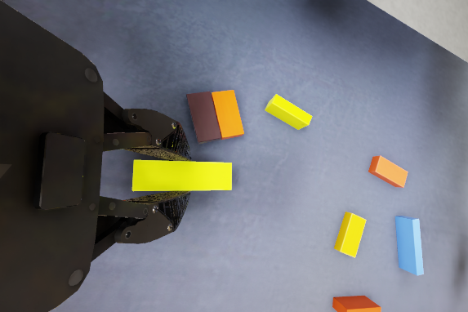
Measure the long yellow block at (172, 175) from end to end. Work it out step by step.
Physical size ≈ 9.0 cm
Opposite edges: (133, 175), (231, 175)
Apparent size = 231 − 133 = 98 px
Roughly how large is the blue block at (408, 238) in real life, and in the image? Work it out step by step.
Physical size ≈ 8.6 cm
Opposite edges: (406, 216), (411, 272)
Apparent size = √((411 − 406)² + (272 − 216)²) = 56 px
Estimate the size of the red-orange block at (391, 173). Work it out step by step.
Physical size ≈ 6.6 cm
Opposite edges: (370, 161), (405, 181)
Apparent size = √((405 − 370)² + (181 − 161)²) = 40 px
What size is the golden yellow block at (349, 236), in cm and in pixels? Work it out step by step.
Physical size ≈ 5.7 cm
Opposite edges: (344, 253), (356, 214)
Apparent size = √((356 − 344)² + (253 − 214)²) = 41 px
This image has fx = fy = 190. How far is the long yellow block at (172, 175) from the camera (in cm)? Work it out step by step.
Depth = focal length × physical size ÷ apparent size = 190 × 9.0 ÷ 98 = 17.4 cm
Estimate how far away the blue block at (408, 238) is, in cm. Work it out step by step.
Depth = focal length × physical size ÷ apparent size = 190 × 8.6 ÷ 56 = 29.2 cm
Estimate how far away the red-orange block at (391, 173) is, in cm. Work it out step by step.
Depth = focal length × physical size ÷ apparent size = 190 × 6.6 ÷ 40 = 31.4 cm
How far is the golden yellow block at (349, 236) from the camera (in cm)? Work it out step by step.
Depth = focal length × physical size ÷ apparent size = 190 × 5.7 ÷ 41 = 26.4 cm
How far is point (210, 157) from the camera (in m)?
0.242
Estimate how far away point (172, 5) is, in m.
0.242
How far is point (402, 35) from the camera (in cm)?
35.7
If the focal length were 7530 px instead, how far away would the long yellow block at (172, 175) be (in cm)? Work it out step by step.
Depth = focal length × physical size ÷ apparent size = 7530 × 9.0 ÷ 98 = 691.5 cm
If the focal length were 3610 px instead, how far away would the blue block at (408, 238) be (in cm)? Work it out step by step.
Depth = focal length × physical size ÷ apparent size = 3610 × 8.6 ÷ 56 = 554.4 cm
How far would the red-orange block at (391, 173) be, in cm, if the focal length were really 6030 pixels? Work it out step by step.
Depth = focal length × physical size ÷ apparent size = 6030 × 6.6 ÷ 40 = 995.0 cm
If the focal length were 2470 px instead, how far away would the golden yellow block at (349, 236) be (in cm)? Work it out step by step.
Depth = focal length × physical size ÷ apparent size = 2470 × 5.7 ÷ 41 = 343.4 cm
